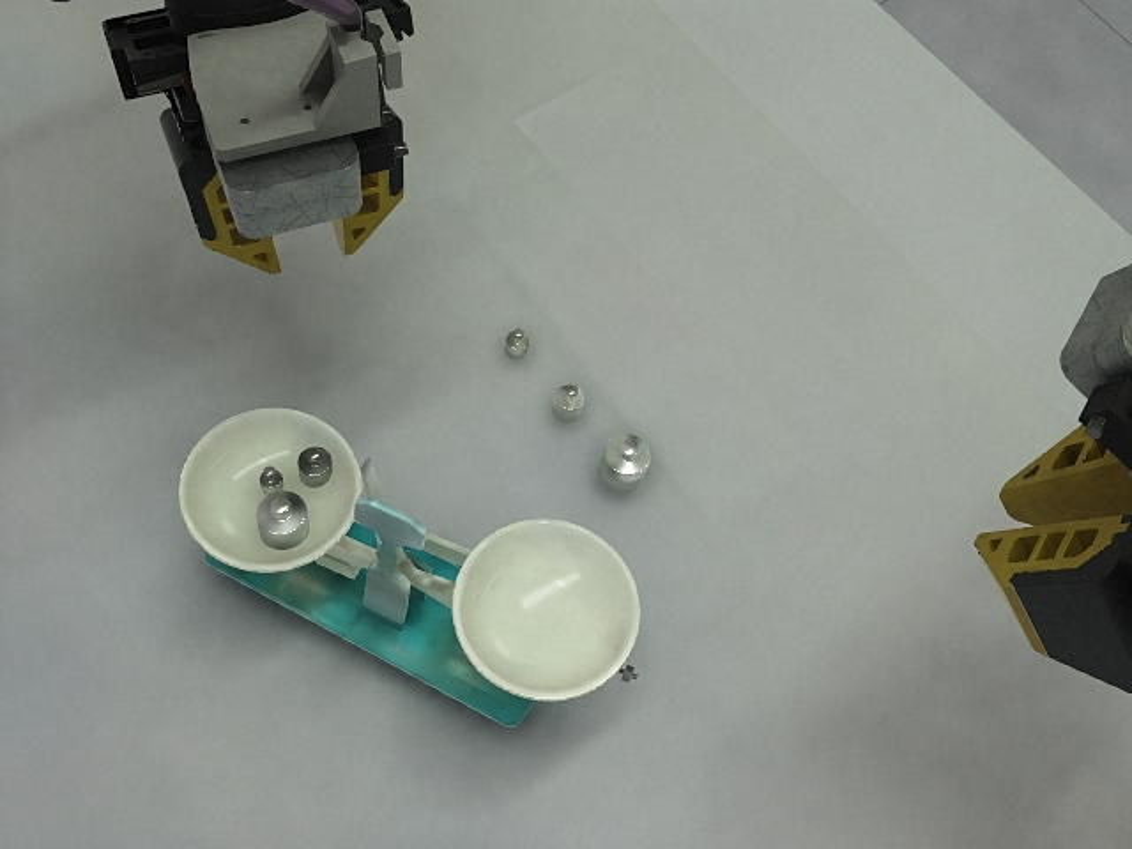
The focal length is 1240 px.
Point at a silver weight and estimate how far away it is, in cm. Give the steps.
Position in the image: (632, 458)
Edge pixels: (611, 491), (636, 435)
Size in pixels = √((636 − 611)² + (491 − 435)²) = 61 px
Actual size ≈ 3.0 cm
Distance = focal length × actual size / size in pixels = 1240 × 3.0 / 61 = 61.0 cm
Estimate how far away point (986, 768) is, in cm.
56.7
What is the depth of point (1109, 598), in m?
0.355
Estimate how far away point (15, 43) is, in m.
0.674
